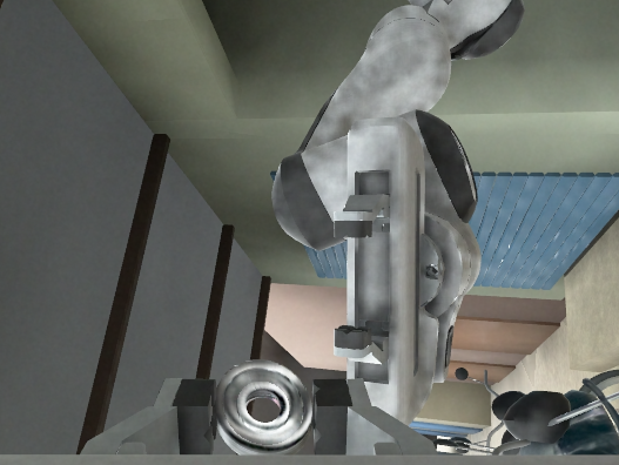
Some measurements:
is the ball bearing at x=293, y=411 further away than 3 inches from cam
Reply YES or NO. Answer: YES.
Checking: how far is the point at x=442, y=288 from the ball bearing at x=293, y=411? Answer: About 10.1 inches.
Along the camera's depth axis, how much farther is the point at x=302, y=149 than the point at x=35, y=458? Answer: About 18.2 inches.
Which is farther out, the point at x=442, y=288 or the point at x=226, y=437? Answer: The point at x=442, y=288.
